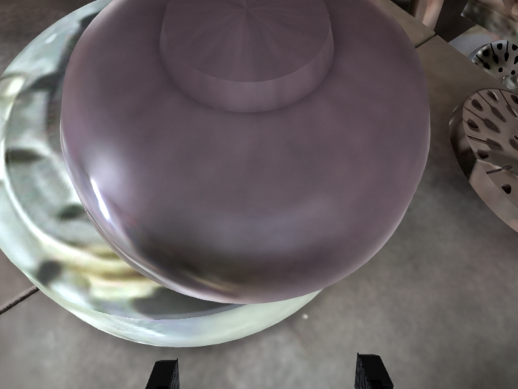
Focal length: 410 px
Input: From the gripper's perspective, how far above or below its aim is the purple rounded shell located at (189, 118)? Use a full sentence.
Output: In the tool frame, the up-or-down offset from the tool line to the purple rounded shell located at (189, 118) is 10.0 cm up.
Input: what's the forward distance to the purple rounded shell located at (189, 118) from the fingertips along the approach axis
Use a full sentence.
Output: The forward offset of the purple rounded shell located at (189, 118) from the gripper's fingertips along the approach axis is 1.6 cm.
Input: Is the purple rounded shell located at (189, 118) located at the right of the gripper, in this picture?
Output: no
